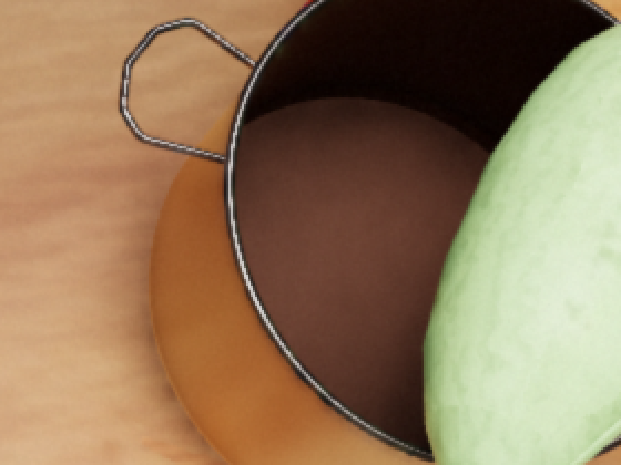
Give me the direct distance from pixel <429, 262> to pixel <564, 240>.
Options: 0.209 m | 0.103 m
0.103 m

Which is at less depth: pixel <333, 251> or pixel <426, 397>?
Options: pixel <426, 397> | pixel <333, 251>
pixel <426, 397>

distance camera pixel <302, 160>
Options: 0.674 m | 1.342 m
0.674 m

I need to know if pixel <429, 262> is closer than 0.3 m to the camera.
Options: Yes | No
No

